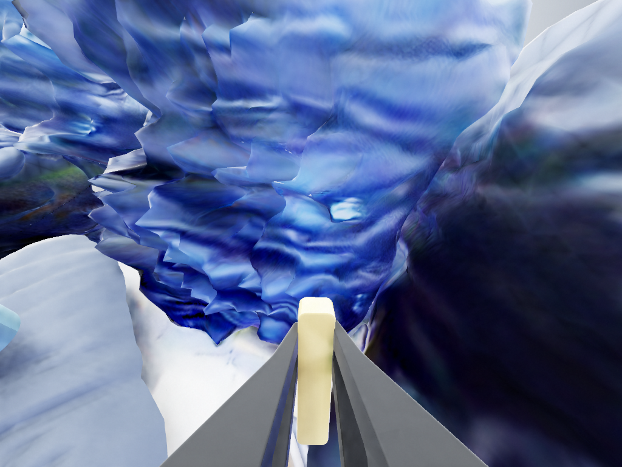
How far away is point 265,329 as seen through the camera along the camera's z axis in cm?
29.1

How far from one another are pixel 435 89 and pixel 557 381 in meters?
0.210

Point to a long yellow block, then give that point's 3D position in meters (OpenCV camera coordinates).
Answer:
(319, 325), at (0.004, 0.044, 0.088)

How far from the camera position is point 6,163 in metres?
0.254

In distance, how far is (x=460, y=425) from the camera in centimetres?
14.5

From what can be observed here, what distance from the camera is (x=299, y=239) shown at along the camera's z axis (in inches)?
8.83

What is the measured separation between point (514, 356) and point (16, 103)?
795 millimetres

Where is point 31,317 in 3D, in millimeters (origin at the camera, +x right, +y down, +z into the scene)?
(-288, 86, 192)

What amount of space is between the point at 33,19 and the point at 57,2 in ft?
0.107

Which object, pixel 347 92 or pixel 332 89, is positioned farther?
pixel 332 89

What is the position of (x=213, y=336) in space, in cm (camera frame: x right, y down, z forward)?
(-15.5, 16.3, 29.5)

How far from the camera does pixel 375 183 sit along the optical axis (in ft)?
0.576

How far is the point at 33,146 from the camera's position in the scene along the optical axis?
0.895 feet

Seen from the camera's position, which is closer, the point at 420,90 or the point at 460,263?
the point at 420,90

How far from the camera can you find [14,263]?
0.230 metres

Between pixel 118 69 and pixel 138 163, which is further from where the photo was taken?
pixel 138 163

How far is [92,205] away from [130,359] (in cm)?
37.8

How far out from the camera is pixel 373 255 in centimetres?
23.3
